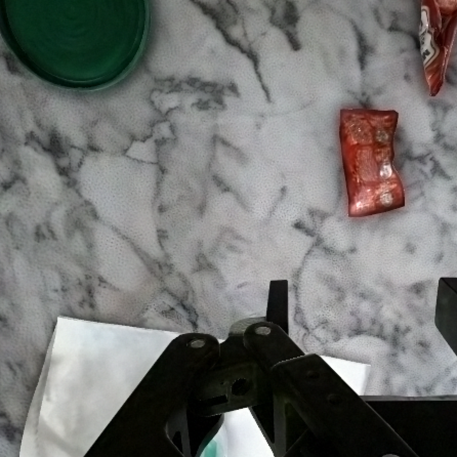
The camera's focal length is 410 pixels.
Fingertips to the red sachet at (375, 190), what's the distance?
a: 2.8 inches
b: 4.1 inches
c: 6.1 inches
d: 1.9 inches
b

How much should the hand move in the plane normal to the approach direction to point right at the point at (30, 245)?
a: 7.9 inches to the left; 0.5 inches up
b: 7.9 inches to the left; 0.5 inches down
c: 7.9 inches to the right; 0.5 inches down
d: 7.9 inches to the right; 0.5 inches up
b

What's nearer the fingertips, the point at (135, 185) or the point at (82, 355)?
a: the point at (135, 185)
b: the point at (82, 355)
a

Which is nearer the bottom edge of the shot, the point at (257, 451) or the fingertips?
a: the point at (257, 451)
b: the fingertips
a

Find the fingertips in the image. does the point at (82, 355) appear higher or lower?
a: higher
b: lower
b

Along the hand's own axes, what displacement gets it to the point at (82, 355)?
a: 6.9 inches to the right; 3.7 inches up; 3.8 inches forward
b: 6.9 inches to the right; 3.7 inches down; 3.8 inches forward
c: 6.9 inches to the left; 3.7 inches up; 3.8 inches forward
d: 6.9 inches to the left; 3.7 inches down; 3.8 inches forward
d

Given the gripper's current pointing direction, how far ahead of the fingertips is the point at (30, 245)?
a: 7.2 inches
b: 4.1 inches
b

